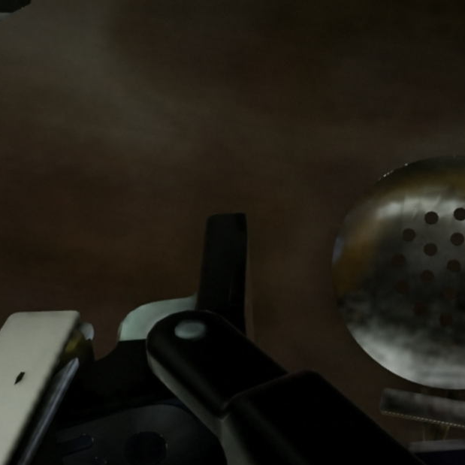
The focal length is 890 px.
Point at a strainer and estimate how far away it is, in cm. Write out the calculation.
Location: (402, 328)
Edge pixels: (454, 156), (454, 388)
Apparent size = 388 − 156 = 232 px
Physical size ≈ 4.4 cm
Depth = focal length × physical size ÷ apparent size = 890 × 4.4 ÷ 232 = 16.9 cm
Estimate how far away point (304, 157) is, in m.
0.225
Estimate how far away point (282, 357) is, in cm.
22.3
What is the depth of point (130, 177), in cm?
22.3
